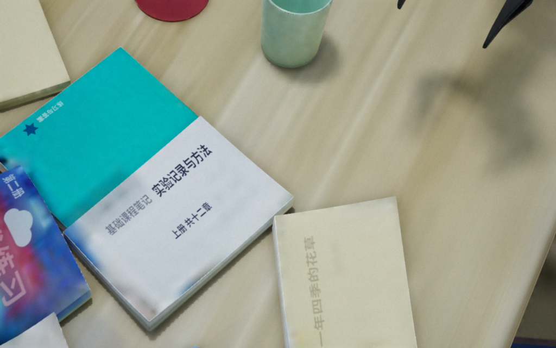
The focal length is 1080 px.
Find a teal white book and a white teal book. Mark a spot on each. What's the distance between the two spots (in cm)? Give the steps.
Teal white book: pixel (117, 132), depth ≈ 116.4 cm
White teal book: pixel (221, 212), depth ≈ 112.7 cm
Difference across the image ≈ 14.2 cm
Depth difference = 116.4 - 112.7 = 3.7 cm
Straight-line distance = sqrt(difference across the image^2 + depth difference^2) = sqrt(14.2^2 + 3.7^2) = 14.7 cm
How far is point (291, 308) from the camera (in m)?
1.076
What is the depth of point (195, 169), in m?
1.150
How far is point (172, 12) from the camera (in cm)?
127.1
